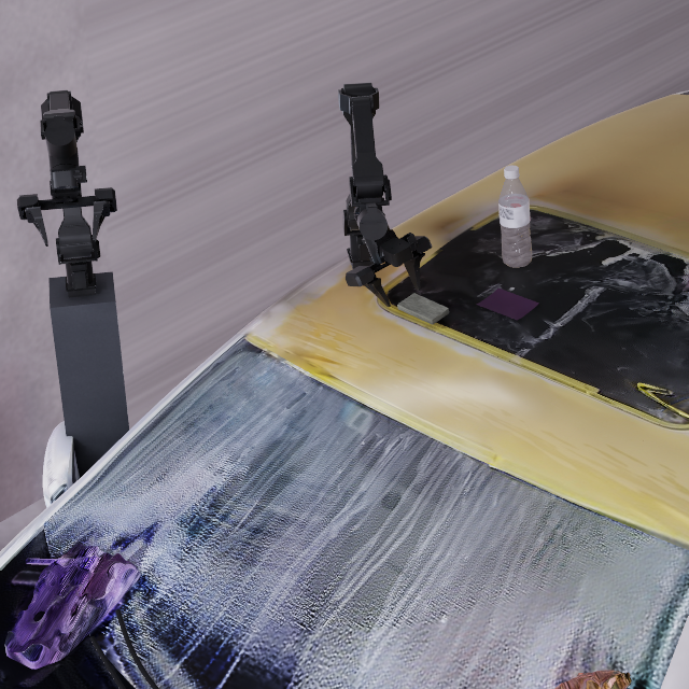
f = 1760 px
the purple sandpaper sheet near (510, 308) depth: 3.64 metres
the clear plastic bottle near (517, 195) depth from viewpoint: 3.69 metres
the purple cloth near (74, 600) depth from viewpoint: 3.46 metres
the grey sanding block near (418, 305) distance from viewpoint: 3.68 metres
